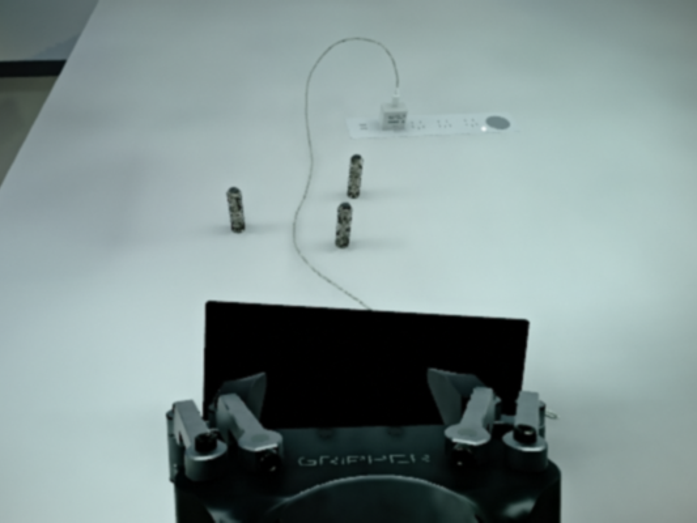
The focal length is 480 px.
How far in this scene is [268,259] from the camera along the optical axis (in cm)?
52.6

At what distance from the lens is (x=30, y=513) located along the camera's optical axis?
1.106 ft

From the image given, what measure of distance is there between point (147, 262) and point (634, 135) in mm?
730

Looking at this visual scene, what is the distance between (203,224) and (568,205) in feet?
1.50

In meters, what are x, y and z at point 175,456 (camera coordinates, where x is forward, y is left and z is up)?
(0.150, 0.055, -0.063)

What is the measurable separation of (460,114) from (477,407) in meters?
0.70

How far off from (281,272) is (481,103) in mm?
487

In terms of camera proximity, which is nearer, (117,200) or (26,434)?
(26,434)

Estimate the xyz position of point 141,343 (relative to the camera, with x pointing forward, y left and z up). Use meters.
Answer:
(0.441, 0.195, -0.077)

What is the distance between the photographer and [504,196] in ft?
2.07

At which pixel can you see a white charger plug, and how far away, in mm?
[389, 117], 701 mm

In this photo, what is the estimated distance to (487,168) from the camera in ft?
2.21

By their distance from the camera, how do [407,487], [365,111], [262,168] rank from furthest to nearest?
[365,111] > [262,168] > [407,487]

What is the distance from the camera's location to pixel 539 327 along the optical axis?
0.49 m

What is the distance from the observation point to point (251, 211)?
0.58 metres

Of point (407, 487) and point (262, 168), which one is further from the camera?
point (262, 168)

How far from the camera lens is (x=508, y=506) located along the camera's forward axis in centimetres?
10.4

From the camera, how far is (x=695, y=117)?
2.655ft
